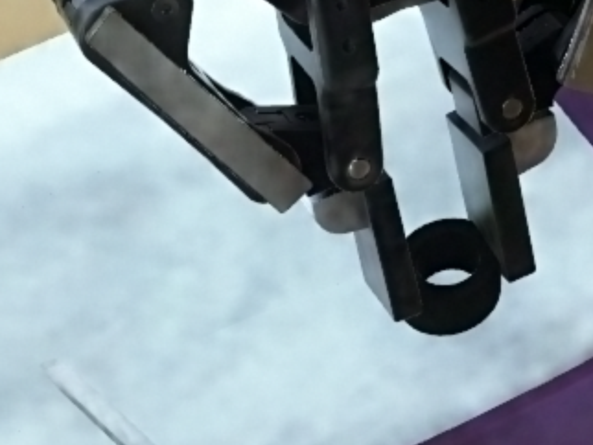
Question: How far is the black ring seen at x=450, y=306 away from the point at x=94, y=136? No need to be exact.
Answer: 14 cm.

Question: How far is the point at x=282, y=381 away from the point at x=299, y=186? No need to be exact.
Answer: 8 cm.

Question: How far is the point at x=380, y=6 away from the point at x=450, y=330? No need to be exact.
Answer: 8 cm.

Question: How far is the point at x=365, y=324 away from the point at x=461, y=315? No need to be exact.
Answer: 5 cm.

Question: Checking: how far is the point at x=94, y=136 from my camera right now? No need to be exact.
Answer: 49 cm.

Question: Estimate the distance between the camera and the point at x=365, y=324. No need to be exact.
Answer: 44 cm.

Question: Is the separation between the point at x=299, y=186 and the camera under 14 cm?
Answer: No.

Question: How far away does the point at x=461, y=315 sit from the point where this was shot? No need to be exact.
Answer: 39 cm.

